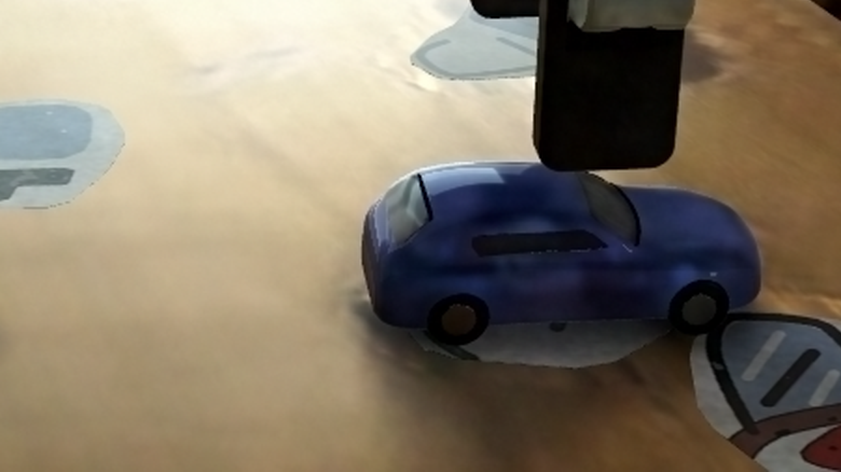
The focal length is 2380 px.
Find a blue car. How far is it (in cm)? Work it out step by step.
Location: (646, 247)
Opposite edges: (361, 259), (756, 240)
Span in the image = √((756 - 361)² + (259 - 240)²) = 395 px
Physical span ≈ 6.9 cm
Depth = focal length · physical span / span in the image = 2380 · 6.9 / 395 = 41.6 cm
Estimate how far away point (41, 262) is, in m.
0.42
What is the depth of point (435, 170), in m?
0.41
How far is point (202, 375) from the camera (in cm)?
39.2
